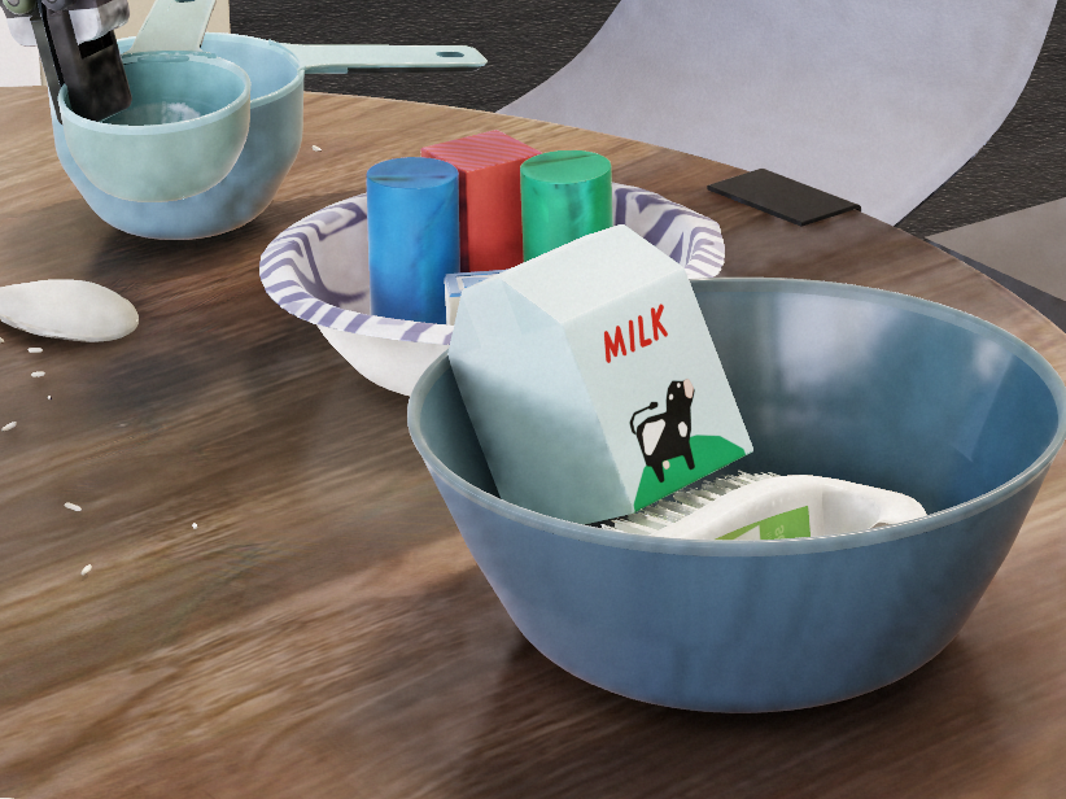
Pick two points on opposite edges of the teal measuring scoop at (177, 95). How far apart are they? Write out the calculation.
Physical span ≈ 6.3 cm
Edge pixels: (66, 141), (242, 69)
Span in the image = √((242 - 66)² + (141 - 69)²) = 190 px
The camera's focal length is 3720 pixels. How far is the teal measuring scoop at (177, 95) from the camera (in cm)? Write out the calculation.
Distance from the camera = focal length · physical span / span in the image = 3720 · 6.3 / 190 = 123.3 cm
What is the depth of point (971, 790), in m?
0.926
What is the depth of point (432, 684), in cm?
99.0
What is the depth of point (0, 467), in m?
1.133
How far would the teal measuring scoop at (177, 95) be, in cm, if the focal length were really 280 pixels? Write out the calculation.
Distance from the camera = focal length · physical span / span in the image = 280 · 6.3 / 190 = 9.3 cm
